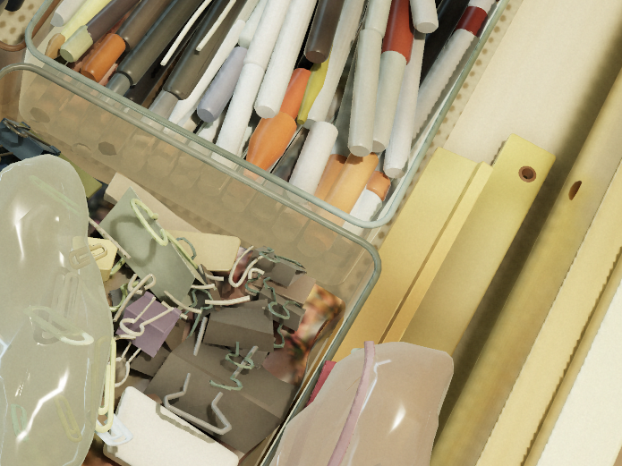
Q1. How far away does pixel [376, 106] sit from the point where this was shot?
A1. 75.5 cm

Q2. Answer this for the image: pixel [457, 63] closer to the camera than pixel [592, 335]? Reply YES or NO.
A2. NO

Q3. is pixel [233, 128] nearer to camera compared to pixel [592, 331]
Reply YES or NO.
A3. NO

